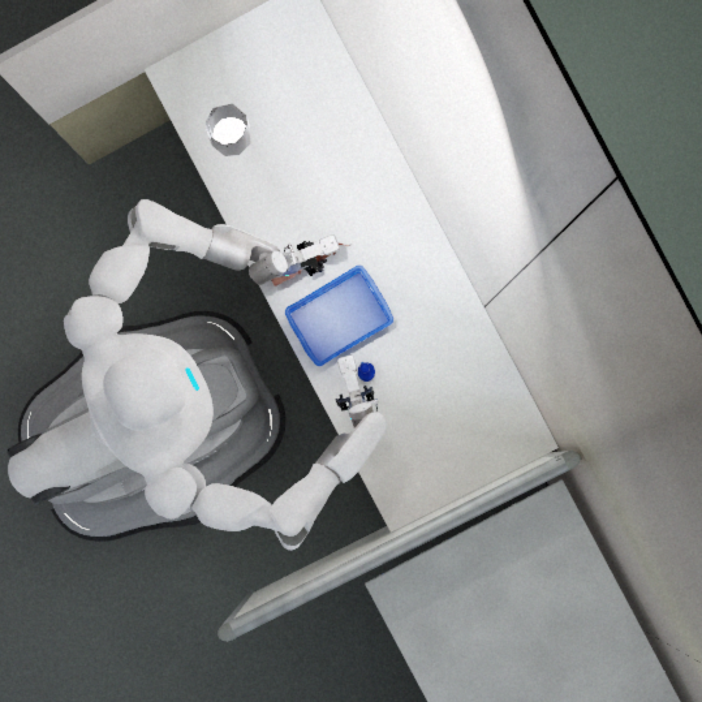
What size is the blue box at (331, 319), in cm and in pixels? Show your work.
Real size ≈ 25.0 cm
Endpoints: (298, 339), (380, 291)
Apparent size = √((380 - 298)² + (339 - 291)²) = 95 px
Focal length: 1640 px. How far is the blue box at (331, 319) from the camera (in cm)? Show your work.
Depth = focal length × real size / apparent size = 1640 × 25.0 / 95 = 431.6 cm
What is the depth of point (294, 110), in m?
4.392
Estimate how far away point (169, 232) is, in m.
3.998
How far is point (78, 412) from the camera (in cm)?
498.4
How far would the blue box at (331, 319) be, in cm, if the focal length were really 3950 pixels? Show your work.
Depth = focal length × real size / apparent size = 3950 × 25.0 / 95 = 1039.5 cm
